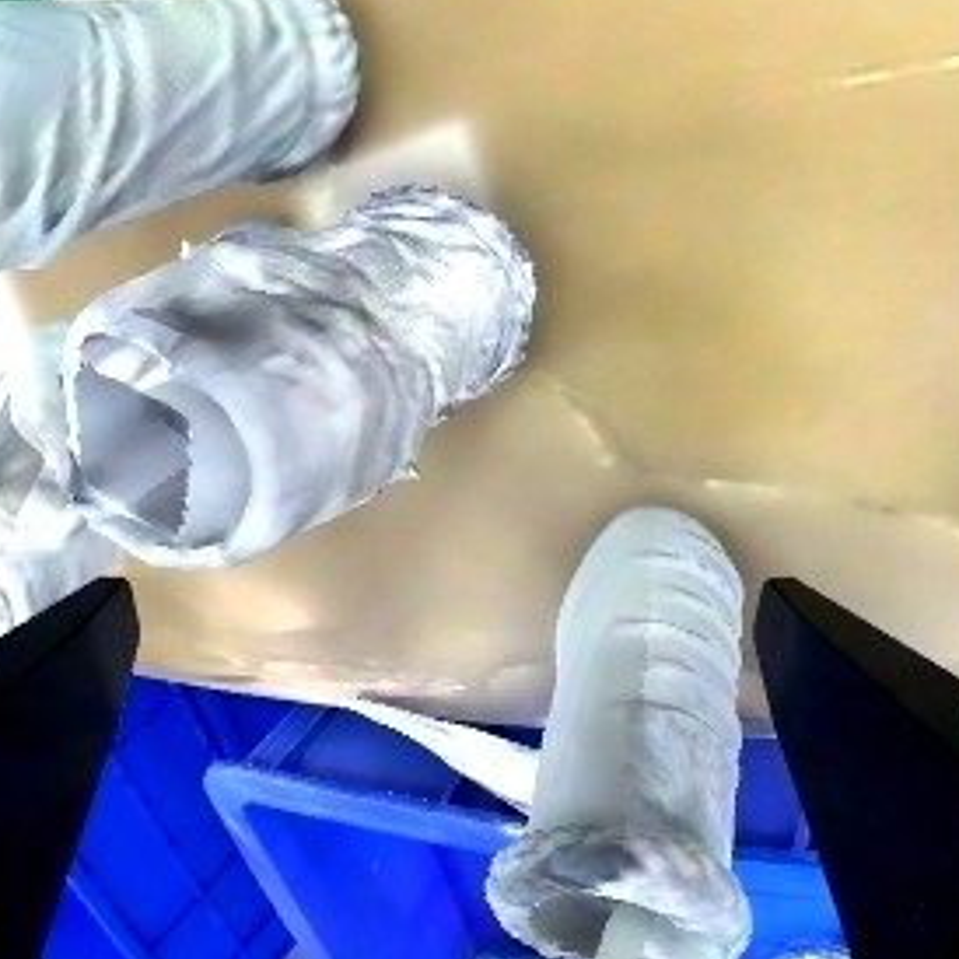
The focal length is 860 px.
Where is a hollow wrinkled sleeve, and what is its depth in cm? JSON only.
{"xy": [348, 362], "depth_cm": 16.6}
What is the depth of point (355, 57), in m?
0.24
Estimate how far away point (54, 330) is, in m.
0.21
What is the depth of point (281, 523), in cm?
15.8
